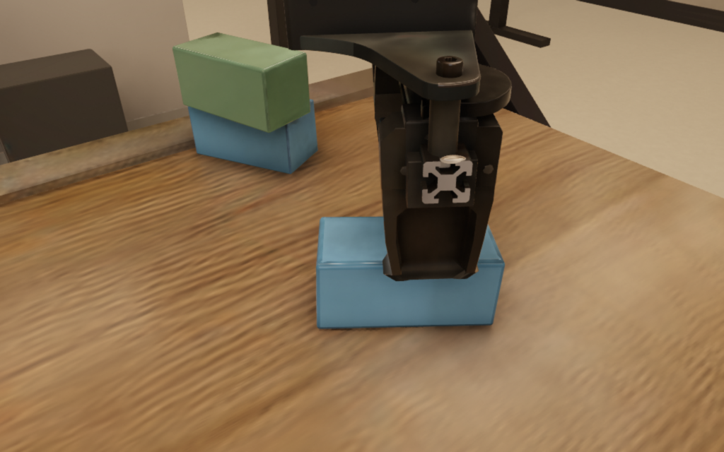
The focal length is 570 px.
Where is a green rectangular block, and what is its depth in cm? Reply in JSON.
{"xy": [272, 77], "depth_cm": 24.9}
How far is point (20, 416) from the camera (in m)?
0.17
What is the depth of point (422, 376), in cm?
18.0
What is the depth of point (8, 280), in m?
0.22
